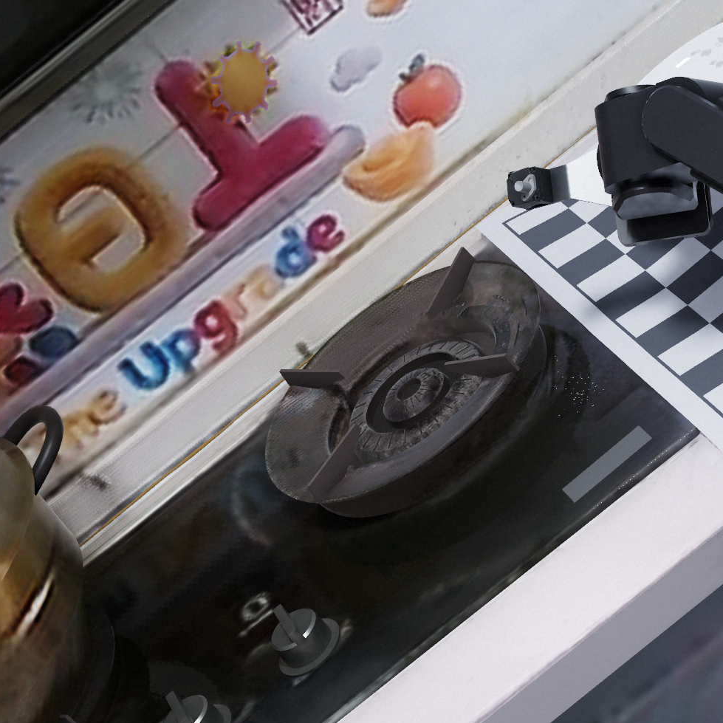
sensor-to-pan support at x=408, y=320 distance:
2.1 m
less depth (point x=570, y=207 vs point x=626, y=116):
point x=626, y=116
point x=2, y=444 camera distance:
2.0 m
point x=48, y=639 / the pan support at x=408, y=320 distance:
0.4 m
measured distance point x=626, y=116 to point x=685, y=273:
0.3 m
